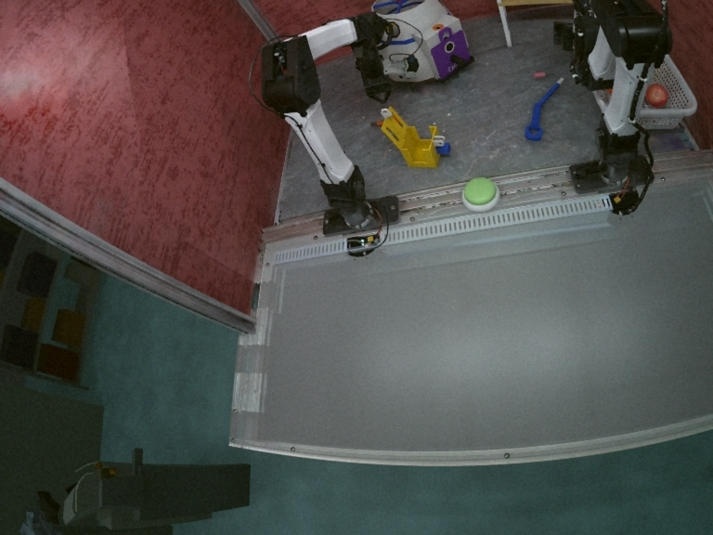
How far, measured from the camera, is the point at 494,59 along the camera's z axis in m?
0.94

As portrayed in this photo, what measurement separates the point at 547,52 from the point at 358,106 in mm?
615

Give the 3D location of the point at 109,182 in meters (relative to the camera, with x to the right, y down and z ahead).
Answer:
(-0.470, -0.161, 0.581)

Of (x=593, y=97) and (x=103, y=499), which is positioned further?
(x=103, y=499)

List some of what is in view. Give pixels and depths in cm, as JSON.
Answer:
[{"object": "hatch", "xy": [455, 51], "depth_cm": 89.2}, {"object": "yellow container", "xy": [411, 144], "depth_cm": 89.8}, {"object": "green round button", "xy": [473, 192], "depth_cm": 76.2}]

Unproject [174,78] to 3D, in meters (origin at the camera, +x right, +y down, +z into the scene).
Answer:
(-0.444, -0.459, 0.742)

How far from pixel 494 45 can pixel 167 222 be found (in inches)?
41.82

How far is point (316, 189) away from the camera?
1009mm

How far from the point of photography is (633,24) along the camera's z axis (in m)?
0.33

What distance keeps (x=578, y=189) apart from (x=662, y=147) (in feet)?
0.92

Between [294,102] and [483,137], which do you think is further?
[483,137]

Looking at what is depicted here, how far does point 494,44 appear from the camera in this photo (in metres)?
0.96

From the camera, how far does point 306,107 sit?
603mm

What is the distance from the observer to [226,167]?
91.3 centimetres

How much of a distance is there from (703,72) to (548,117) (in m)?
0.44

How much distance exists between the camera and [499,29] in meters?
0.98

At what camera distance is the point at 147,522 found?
119.6 centimetres
